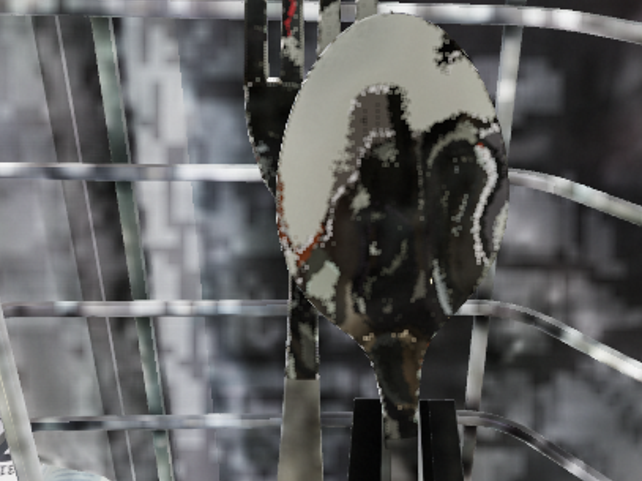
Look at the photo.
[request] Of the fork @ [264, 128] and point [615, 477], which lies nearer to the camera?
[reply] The fork @ [264, 128] is in front.
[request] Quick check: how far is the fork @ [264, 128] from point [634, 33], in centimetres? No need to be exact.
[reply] Roughly 6 cm.
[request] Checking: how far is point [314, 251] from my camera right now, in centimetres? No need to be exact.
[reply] 12 cm.
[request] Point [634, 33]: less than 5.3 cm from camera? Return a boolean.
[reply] False
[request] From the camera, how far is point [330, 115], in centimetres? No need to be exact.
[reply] It's 11 cm away.
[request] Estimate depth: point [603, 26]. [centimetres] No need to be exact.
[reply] 12 cm or so.
